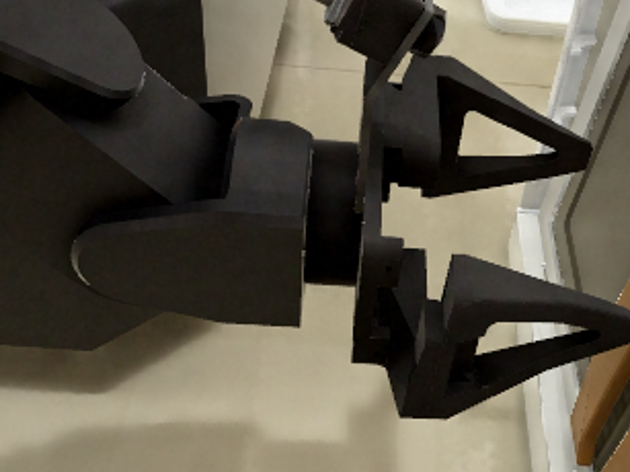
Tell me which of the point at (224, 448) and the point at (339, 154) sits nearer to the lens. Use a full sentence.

Of the point at (339, 154) and the point at (224, 448), the one nearer the lens is the point at (339, 154).

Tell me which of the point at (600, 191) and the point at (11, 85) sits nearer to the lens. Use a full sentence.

Of the point at (11, 85) and the point at (600, 191), the one nearer the lens is the point at (11, 85).

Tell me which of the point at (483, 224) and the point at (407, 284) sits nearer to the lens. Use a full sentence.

Of the point at (407, 284) and the point at (483, 224), the one nearer the lens is the point at (407, 284).

